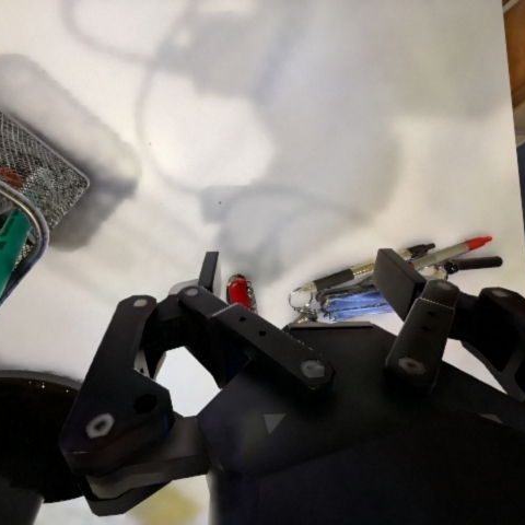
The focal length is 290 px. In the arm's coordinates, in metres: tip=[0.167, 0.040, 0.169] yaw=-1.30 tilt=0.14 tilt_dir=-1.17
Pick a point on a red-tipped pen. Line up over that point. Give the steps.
Red-tipped pen: pixel (430, 258)
Where the gripper would land: (264, 214)
Error right in the image: about 0.169 m
Error up in the image: about -0.053 m
Image right, in the arm's axes = (cos(yaw), sin(yaw)) = (cos(-1.30), sin(-1.30)) = (0.267, -0.964)
Image up, in the arm's axes = (-sin(yaw), cos(yaw)) = (0.964, 0.267)
Move = error right * image right + error up * image up = 0.169 * (0.267, -0.964) + (-0.053) * (0.964, 0.267) = (-0.006, -0.177) m
Target = tip + move = (0.167, 0.040) + (-0.006, -0.177) = (0.161, -0.137) m
Distance to move = sqrt((-0.006)^2 + (-0.177)^2) = 0.177 m
Lined up before the move (within 0.02 m)? 0.177 >= 0.02, so no
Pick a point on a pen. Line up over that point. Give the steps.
Pen: pixel (346, 278)
Where the gripper would land: (264, 214)
Error right in the image: about 0.078 m
Error up in the image: about -0.065 m
Image right, in the arm's axes = (cos(yaw), sin(yaw)) = (cos(-1.30), sin(-1.30)) = (0.267, -0.964)
Image up, in the arm's axes = (-sin(yaw), cos(yaw)) = (0.964, 0.267)
Move = error right * image right + error up * image up = 0.078 * (0.267, -0.964) + (-0.065) * (0.964, 0.267) = (-0.042, -0.093) m
Target = tip + move = (0.167, 0.040) + (-0.042, -0.093) = (0.125, -0.053) m
Distance to move = sqrt((-0.042)^2 + (-0.093)^2) = 0.102 m
Lined up before the move (within 0.02 m)? 0.102 >= 0.02, so no
